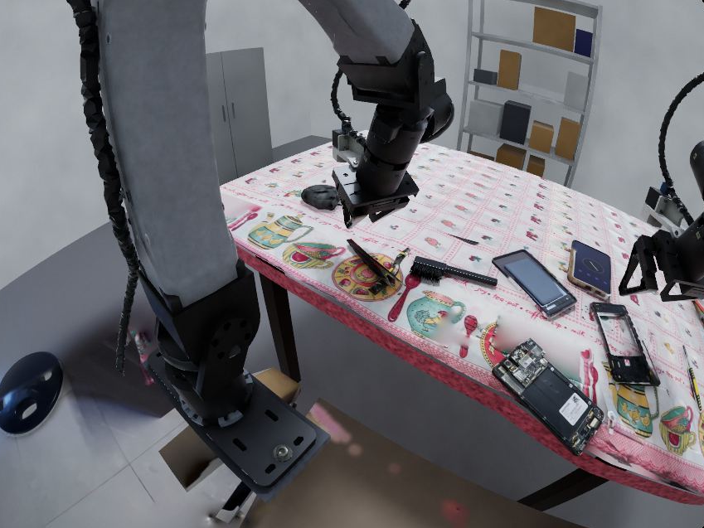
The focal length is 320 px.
What's the z-distance of the circuit board at (536,364) from the camera in cm? No need to be exact. Close to 32 cm.
Measure how far the black cleaning brush at (439,269) and the smartphone at (594,280) are from each other. (in cm) No need to be exact. Roughly 29 cm in a straight line.
How far do you reckon the dark tweezers at (372,263) is from the rectangular phone component at (515,270) in cm? No need to be exact. roughly 23 cm
What is the depth value of the smartphone at (594,280) in cm? No need to be exact. The smartphone at (594,280) sits about 44 cm away.
please estimate depth for the rectangular phone component at (515,270)
(in cm) No need to be exact. Around 46 cm.
What is the direct line distance between pixel (93,62) and the circuit board at (536,364) in cm? No need to be exact. About 46 cm, straight-line.
Tell me the distance from the camera to the dark tweezers at (372,263). (in cm) No need to be exact. 46 cm from the camera.
